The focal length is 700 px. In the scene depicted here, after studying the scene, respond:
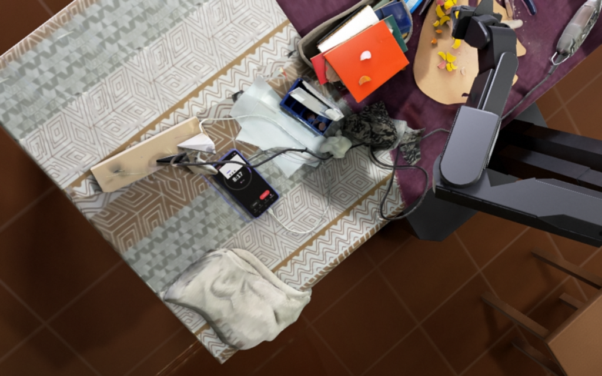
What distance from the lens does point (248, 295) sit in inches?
64.27

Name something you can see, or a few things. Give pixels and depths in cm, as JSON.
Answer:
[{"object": "patterned rag", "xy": [365, 124], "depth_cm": 164.2}, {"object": "off-white cloth", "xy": [247, 298], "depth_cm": 163.3}, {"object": "square orange tile", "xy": [347, 52], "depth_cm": 153.8}]

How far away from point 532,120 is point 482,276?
0.72 m

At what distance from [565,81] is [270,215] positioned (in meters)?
1.63

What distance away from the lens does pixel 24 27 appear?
80.94 inches

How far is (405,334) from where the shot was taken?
9.061ft

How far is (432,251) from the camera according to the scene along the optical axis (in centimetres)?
271.3

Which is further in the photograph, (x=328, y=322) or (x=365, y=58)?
(x=328, y=322)

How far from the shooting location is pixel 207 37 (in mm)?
1500

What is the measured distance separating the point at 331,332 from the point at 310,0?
1.46 m

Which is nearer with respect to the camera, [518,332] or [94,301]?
[94,301]

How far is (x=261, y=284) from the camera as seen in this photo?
1644 mm

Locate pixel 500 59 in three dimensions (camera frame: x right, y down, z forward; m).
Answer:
(0.402, -0.260, 1.416)

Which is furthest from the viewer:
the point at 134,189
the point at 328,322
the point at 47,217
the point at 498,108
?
the point at 328,322

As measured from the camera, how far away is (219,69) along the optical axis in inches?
60.01

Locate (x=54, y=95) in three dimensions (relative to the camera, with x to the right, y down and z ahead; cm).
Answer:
(-50.0, -18.8, 142.5)

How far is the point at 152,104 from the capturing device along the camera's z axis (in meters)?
1.49

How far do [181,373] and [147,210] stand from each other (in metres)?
1.12
